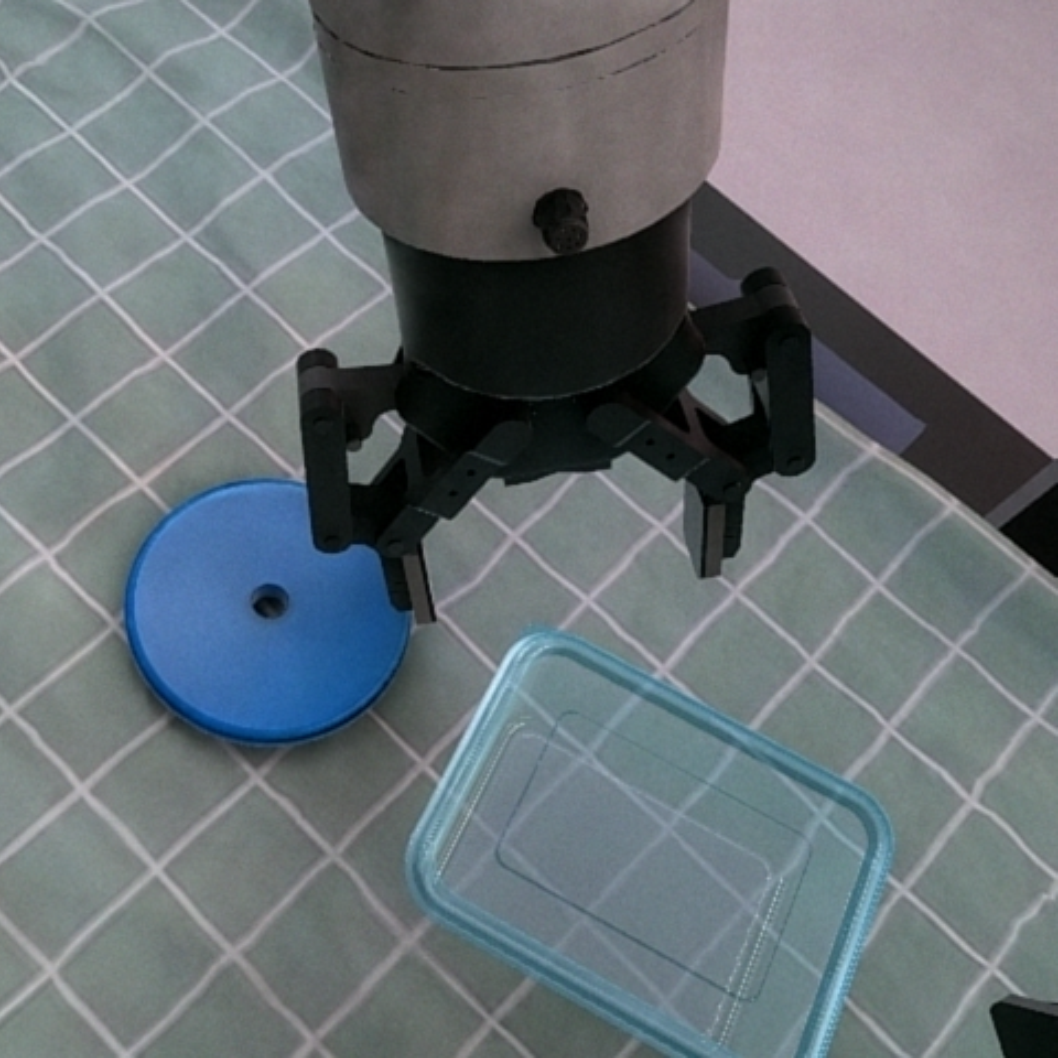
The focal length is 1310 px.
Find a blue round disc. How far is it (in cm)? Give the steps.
Position in the image: (170, 624)
Edge pixels: (162, 520), (358, 717)
Size in pixels = √((358 - 162)² + (717 - 520)²) = 278 px
Actual size ≈ 10.7 cm
Distance from the camera = focal length × actual size / size in pixels = 1310 × 10.7 / 278 = 50.4 cm
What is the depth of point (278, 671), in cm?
48.3
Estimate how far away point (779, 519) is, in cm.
54.9
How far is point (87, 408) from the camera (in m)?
0.535
